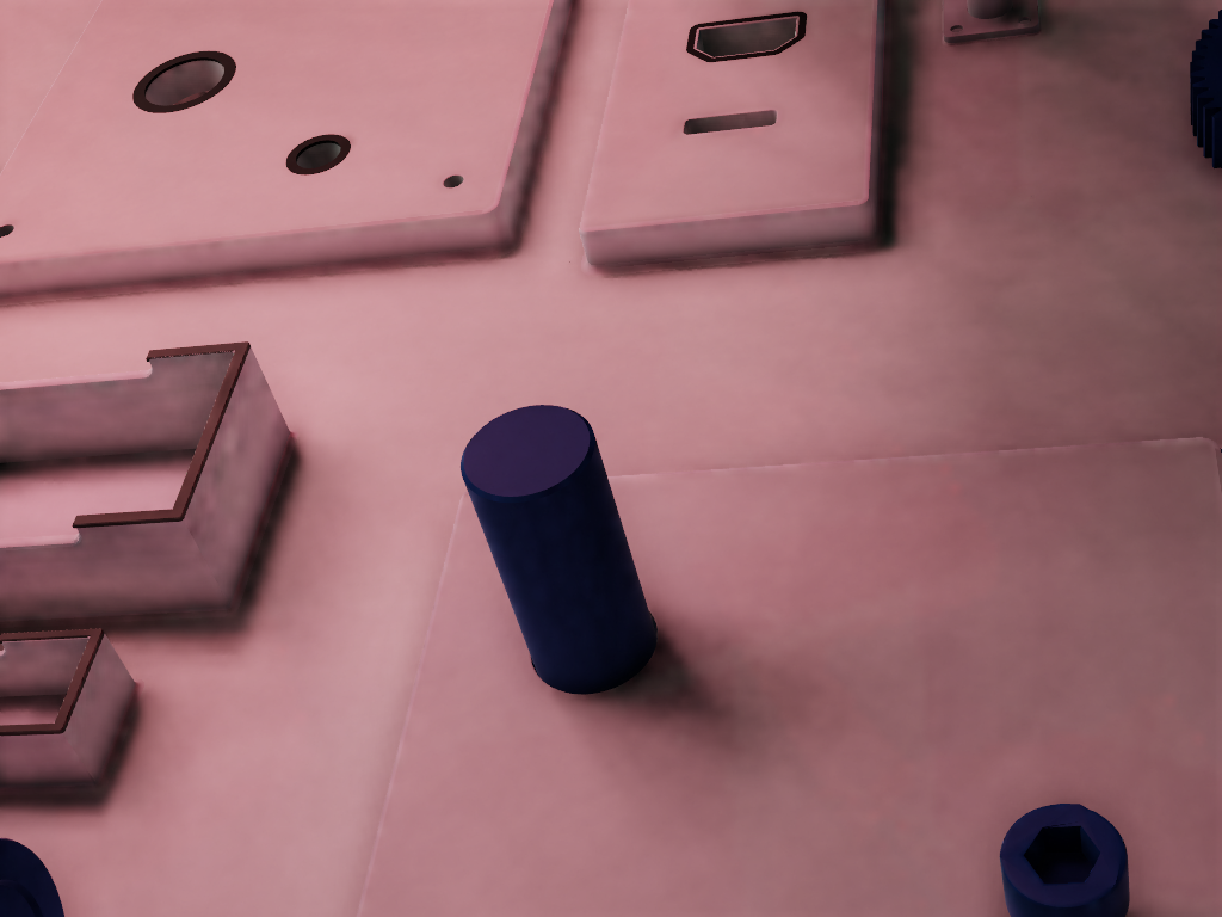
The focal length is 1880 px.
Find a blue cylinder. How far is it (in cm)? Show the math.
Location: (520, 498)
Endpoints: (498, 570), (624, 528)
Size in the image = √((624 − 498)² + (570 − 528)²) = 133 px
Actual size ≈ 1.6 cm
Depth = focal length × actual size / size in the image = 1880 × 1.6 / 133 = 22.6 cm
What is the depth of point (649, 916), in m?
0.214
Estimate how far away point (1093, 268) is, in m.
0.298
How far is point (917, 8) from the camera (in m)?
0.362
